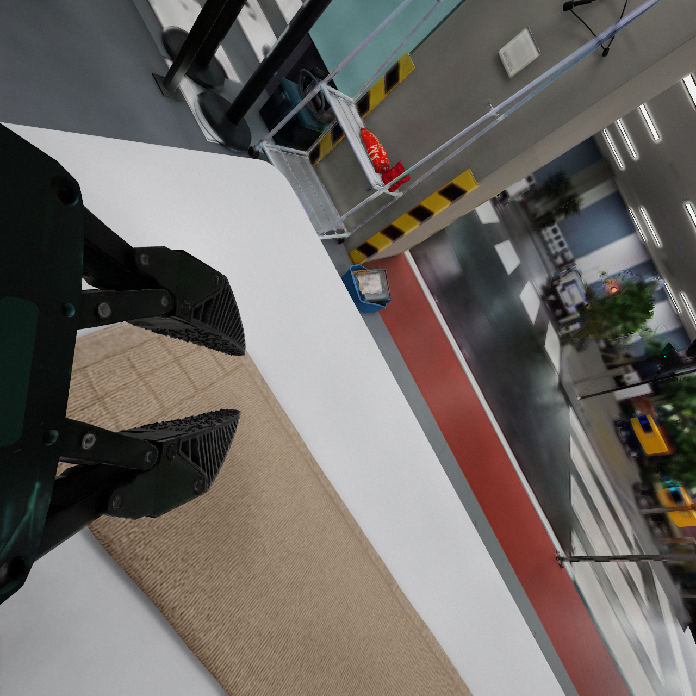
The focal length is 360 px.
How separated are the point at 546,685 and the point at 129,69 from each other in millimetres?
2170

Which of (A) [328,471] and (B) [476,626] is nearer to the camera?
(A) [328,471]

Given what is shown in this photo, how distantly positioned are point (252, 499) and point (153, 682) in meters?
0.11

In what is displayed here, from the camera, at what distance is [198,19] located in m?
1.35

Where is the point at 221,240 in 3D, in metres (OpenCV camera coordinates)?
(-0.128, -0.109, 0.366)

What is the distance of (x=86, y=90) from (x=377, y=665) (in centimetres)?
176.6

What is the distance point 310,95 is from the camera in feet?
5.36

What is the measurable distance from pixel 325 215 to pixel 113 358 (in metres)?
1.92

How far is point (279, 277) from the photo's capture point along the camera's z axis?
412 mm

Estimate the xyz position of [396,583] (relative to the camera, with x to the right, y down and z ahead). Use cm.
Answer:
(4.9, 23.9, 36.8)

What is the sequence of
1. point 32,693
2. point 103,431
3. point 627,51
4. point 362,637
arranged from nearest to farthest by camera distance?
point 103,431, point 32,693, point 362,637, point 627,51

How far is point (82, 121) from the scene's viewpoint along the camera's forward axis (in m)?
1.20

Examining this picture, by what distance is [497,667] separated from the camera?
45.1cm

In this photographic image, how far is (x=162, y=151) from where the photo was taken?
352 millimetres

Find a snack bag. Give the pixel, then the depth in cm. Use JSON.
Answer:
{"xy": [378, 165], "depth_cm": 171.9}

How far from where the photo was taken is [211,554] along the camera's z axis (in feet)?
0.81

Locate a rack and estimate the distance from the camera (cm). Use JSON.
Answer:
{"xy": [304, 183], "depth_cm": 196.3}

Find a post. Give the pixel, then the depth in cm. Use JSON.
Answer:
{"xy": [224, 122], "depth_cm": 170.9}

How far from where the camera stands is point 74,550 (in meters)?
0.20

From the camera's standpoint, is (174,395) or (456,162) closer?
(174,395)
